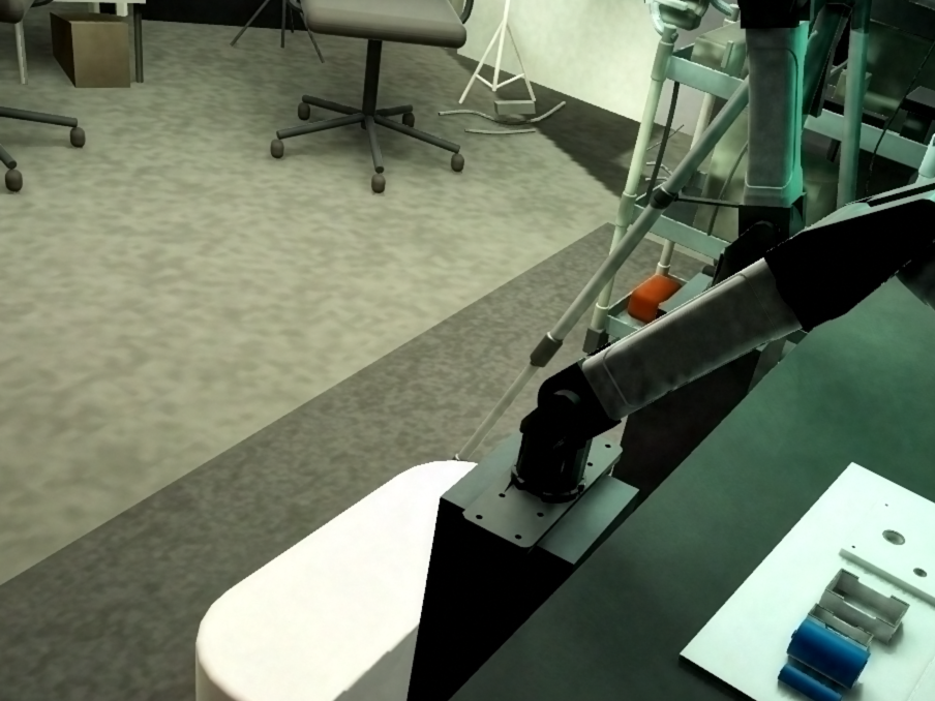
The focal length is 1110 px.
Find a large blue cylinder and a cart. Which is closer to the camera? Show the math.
Large blue cylinder: pixel (817, 651), depth ~ 88.5 cm
Cart: pixel (673, 64), depth ~ 235.3 cm
Depths: 88.5 < 235.3
Answer: large blue cylinder
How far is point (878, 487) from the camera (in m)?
1.13
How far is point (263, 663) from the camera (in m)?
1.44
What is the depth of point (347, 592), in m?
1.57
